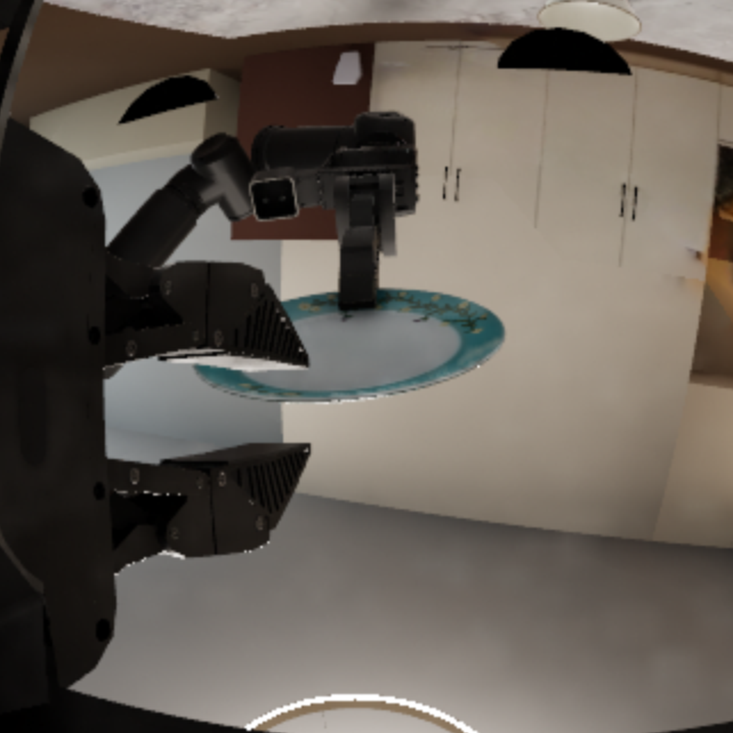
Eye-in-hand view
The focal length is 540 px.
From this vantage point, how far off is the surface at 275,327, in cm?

18.4

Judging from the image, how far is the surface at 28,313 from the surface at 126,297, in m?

0.050

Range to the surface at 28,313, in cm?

6.5

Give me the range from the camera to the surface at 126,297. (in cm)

11.4

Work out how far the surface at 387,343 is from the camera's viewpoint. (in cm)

32.9

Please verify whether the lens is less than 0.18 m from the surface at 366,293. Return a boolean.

False

